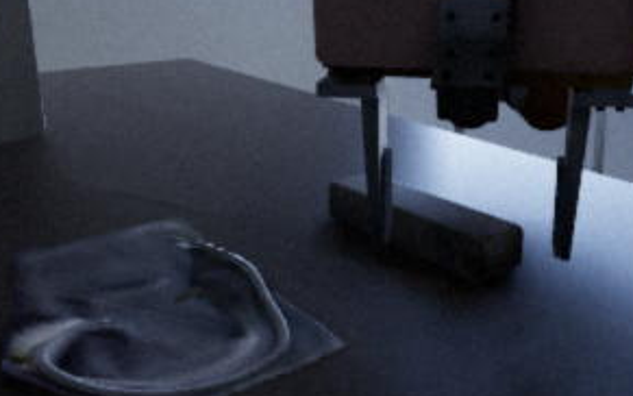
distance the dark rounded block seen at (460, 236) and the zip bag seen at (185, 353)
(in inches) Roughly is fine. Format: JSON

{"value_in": 6}

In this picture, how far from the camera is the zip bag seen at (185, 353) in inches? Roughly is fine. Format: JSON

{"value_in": 13}

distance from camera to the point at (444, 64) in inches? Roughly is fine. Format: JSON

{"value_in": 11}

